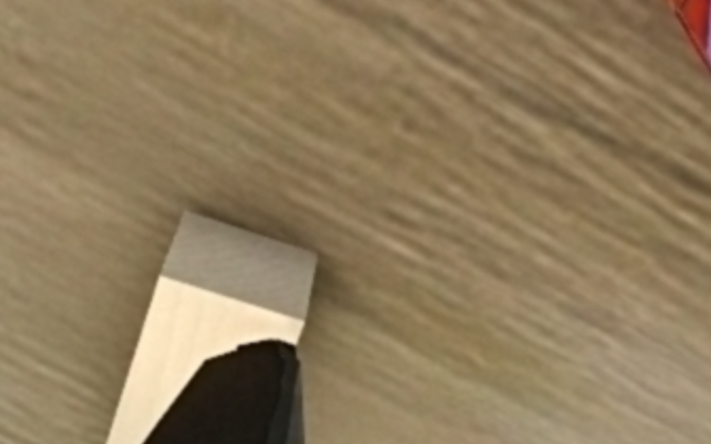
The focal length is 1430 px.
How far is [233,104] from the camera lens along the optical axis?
295 mm

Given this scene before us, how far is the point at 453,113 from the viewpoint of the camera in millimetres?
292

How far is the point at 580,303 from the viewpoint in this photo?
31.0 cm

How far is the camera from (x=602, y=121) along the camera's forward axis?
0.954 feet

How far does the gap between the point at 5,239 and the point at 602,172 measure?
0.128m

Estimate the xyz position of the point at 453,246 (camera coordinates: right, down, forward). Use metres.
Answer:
(0.021, 0.005, 0.306)

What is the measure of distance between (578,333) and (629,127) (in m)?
0.050

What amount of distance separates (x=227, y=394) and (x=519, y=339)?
173 millimetres

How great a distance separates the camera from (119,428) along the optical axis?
11.69 inches

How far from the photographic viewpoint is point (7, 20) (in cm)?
29.0

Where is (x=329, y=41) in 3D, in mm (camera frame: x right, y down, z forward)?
(-5, -36, 287)

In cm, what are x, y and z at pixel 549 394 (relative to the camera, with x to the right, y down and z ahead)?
(4.4, 3.9, 32.2)

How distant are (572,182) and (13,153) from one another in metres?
0.117

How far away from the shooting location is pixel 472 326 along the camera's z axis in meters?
0.315

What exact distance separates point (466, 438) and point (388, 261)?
49 millimetres

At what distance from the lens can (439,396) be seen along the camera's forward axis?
32.4 cm

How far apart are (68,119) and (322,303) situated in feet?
0.219

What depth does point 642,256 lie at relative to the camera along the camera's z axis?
11.98 inches
